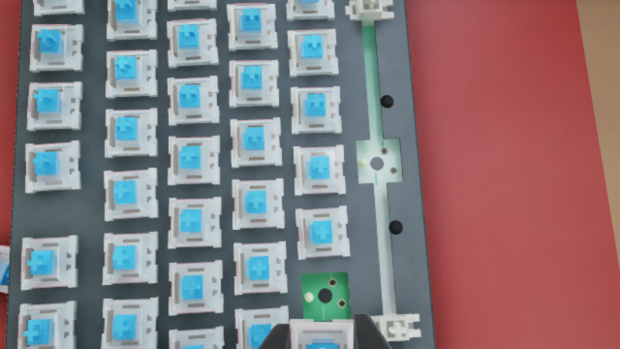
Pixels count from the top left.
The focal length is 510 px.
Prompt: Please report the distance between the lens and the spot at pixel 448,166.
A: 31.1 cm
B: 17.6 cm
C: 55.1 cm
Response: B: 17.6 cm

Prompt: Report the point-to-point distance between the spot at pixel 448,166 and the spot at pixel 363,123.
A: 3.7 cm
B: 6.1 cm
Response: A: 3.7 cm

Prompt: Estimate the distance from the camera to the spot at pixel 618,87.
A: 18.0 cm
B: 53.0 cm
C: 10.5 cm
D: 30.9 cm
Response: A: 18.0 cm

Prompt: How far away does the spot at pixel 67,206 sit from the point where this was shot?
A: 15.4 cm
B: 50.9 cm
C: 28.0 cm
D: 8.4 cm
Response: A: 15.4 cm

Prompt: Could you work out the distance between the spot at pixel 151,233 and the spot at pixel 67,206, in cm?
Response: 2.7 cm

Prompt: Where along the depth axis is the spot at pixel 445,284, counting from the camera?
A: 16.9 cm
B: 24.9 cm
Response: A: 16.9 cm

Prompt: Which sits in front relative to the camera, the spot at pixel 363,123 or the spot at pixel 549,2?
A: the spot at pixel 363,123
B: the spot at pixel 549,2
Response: A: the spot at pixel 363,123

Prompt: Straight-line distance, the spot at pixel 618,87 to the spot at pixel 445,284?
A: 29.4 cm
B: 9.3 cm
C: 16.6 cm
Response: B: 9.3 cm

